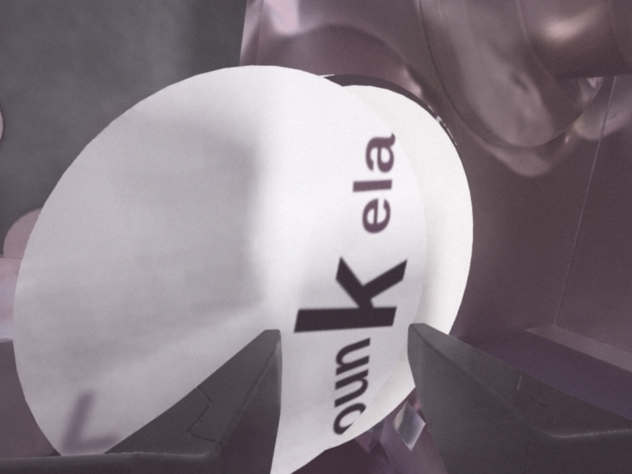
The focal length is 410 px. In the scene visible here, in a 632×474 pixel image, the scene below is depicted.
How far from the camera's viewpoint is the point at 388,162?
0.145 m

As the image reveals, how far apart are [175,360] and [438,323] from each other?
4.74 inches

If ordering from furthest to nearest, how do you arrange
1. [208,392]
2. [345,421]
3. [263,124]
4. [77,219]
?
[345,421], [263,124], [77,219], [208,392]

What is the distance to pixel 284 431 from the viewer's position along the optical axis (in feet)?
0.467

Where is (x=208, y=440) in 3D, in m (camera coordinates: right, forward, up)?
(-0.015, 0.058, -0.028)

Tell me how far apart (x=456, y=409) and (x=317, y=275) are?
67mm

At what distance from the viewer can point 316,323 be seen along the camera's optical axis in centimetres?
14.1

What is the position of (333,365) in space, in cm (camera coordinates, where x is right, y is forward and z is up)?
(0.6, 15.0, -4.7)

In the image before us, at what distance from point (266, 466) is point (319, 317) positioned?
0.062 meters

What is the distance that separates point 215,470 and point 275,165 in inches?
3.26

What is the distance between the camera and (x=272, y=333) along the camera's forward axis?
0.336ft

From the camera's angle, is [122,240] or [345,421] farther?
[345,421]

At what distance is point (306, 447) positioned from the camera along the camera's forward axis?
15.0 centimetres

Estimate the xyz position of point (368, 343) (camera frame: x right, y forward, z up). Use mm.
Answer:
(20, 159, -41)

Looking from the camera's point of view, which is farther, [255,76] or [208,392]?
[255,76]

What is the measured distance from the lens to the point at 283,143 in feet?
0.391

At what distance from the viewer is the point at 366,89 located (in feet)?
0.446

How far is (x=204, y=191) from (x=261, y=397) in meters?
0.055

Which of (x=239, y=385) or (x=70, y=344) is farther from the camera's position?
(x=70, y=344)

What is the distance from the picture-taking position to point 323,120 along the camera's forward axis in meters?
0.126

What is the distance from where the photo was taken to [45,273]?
0.300 feet

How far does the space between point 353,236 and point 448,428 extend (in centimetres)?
7.2

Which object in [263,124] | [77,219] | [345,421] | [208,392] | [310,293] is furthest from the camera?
[345,421]
